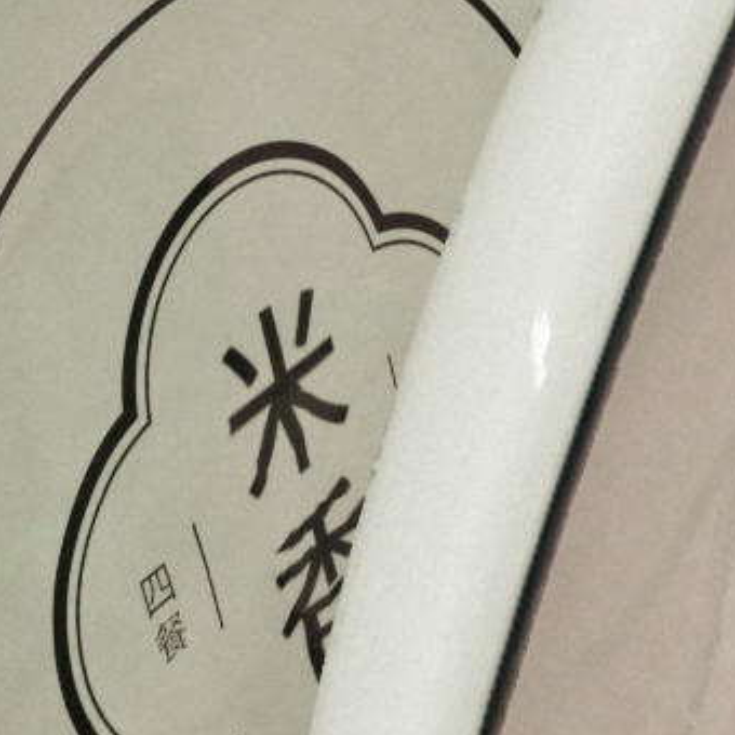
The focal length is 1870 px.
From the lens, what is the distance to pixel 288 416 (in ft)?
0.759

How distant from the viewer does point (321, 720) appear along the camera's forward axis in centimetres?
8.8

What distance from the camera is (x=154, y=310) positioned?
0.687 ft

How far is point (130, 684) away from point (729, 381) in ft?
0.329

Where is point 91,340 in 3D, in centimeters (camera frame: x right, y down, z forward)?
(-3.0, -0.3, 20.2)

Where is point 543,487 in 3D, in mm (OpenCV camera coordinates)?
(7, 5, 74)

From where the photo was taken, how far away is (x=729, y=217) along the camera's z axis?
129 millimetres

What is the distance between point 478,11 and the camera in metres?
0.248

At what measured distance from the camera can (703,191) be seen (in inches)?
4.98

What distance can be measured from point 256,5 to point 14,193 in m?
0.043

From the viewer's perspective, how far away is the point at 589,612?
135 millimetres

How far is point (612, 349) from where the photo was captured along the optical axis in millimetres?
74

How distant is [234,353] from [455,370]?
0.144 m

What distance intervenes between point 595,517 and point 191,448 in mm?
94

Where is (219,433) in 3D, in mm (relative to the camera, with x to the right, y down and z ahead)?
(-17, 8, 221)

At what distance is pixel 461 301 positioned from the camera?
0.264 feet
